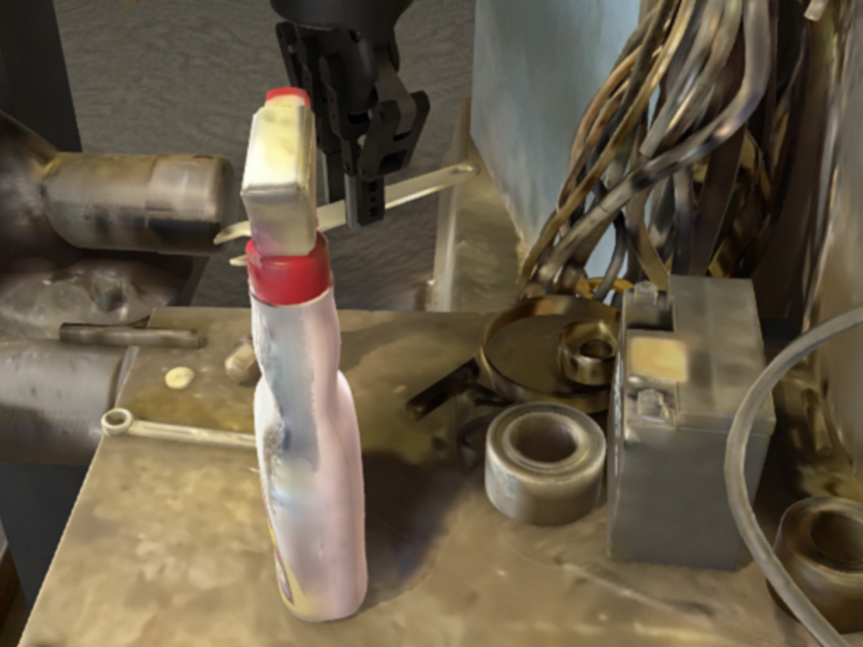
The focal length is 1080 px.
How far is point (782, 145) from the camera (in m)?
0.681
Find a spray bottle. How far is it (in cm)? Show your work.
Pixel: (297, 307)
Endpoints: (257, 359), (339, 350)
Size in the image = sqrt((339 - 257)^2 + (359 - 350)^2) = 82 px
True size ≈ 3.5 cm
Distance from the camera = focal length * true size / size in the image = 1080 * 3.5 / 82 = 46.1 cm
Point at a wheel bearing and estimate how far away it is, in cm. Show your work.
Pixel: (522, 457)
Endpoints: (537, 525), (550, 402)
Size in the image = sqrt((550 - 537)^2 + (525 - 402)^2) = 124 px
True size ≈ 7.1 cm
Distance from the camera = focal length * true size / size in the image = 1080 * 7.1 / 124 = 61.8 cm
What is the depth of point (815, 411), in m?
0.629
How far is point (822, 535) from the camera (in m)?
0.537
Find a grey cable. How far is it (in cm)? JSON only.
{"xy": [828, 327], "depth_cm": 41.7}
